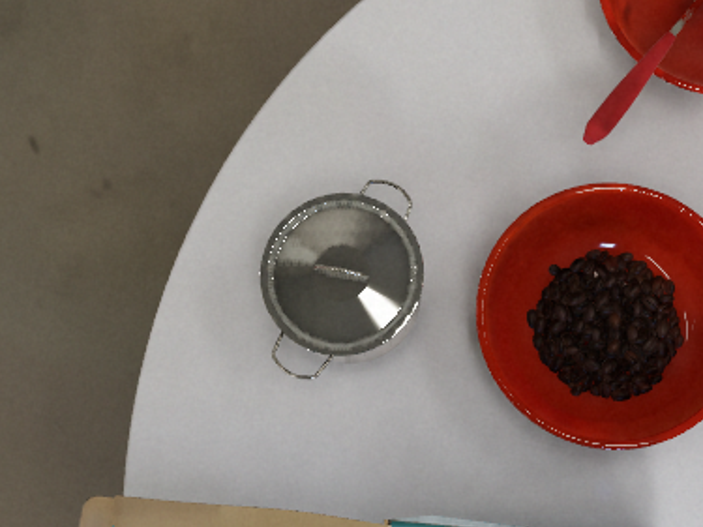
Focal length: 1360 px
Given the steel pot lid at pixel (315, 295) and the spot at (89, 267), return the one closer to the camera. The steel pot lid at pixel (315, 295) sits closer.
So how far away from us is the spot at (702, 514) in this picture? I'd estimate 0.838 m.
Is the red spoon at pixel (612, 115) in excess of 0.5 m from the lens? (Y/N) Y.
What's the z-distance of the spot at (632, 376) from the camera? It's about 0.847 m away.
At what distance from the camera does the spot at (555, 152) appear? Maybe 0.894 m.
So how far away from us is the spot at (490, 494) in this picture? I'd estimate 0.854 m.
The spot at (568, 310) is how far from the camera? It's roughly 0.855 m from the lens.
